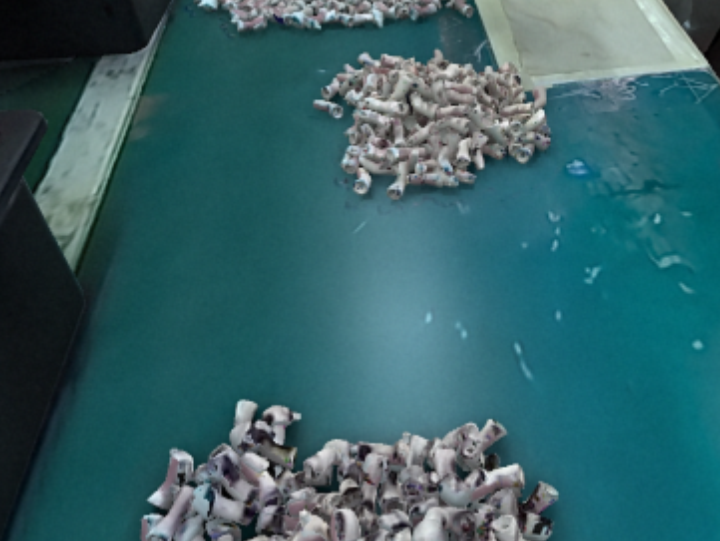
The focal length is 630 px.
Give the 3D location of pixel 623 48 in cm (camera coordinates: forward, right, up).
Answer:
(43.6, 18.8, 15.6)

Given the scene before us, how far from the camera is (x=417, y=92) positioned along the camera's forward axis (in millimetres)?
380

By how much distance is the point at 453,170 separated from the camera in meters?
0.364

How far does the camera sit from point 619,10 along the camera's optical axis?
472 mm

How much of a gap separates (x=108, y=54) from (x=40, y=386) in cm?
31.5

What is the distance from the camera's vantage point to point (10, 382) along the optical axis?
0.891ft

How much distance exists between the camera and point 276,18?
519 mm

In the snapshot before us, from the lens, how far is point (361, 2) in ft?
1.686

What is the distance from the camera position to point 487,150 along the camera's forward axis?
1.232 feet

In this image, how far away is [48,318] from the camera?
30.3 cm

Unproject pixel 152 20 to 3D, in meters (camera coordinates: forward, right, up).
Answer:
(0.529, -0.161, 0.198)

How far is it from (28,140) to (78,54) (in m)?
0.280

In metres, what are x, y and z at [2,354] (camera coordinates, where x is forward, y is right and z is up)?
(0.267, -0.141, -0.034)

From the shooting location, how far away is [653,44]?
43.5cm

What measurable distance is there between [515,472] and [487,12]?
390 millimetres
